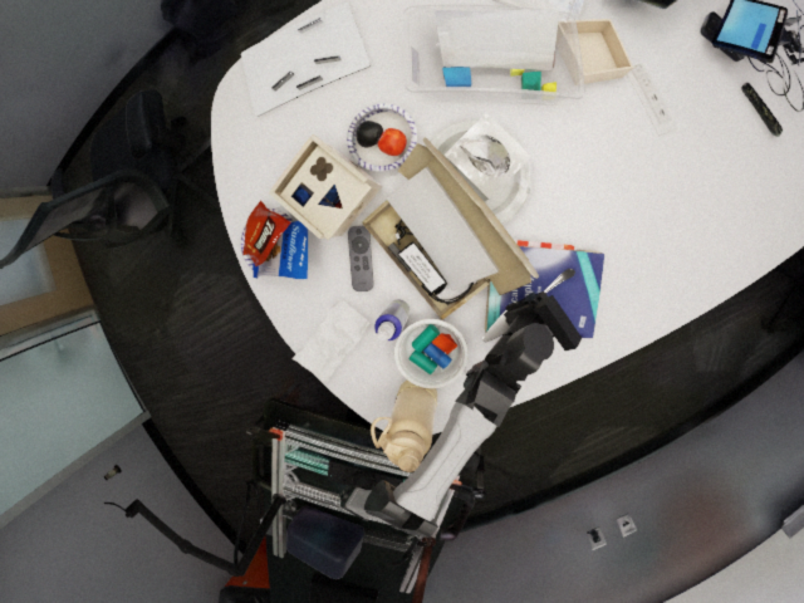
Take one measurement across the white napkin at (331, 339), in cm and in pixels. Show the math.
Physical size ≈ 9.1 cm
Edge pixels: (317, 329), (348, 352)
Apparent size = √((348 - 317)² + (352 - 329)²) = 39 px
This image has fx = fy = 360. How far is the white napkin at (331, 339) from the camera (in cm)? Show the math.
Distance = focal length · physical size / apparent size = 360 · 9.1 / 39 = 84.0 cm
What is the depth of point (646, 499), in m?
1.28
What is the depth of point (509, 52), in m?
0.59
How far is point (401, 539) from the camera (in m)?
0.93
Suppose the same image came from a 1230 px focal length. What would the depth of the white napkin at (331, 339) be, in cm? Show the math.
Distance = focal length · physical size / apparent size = 1230 · 9.1 / 39 = 287.0 cm
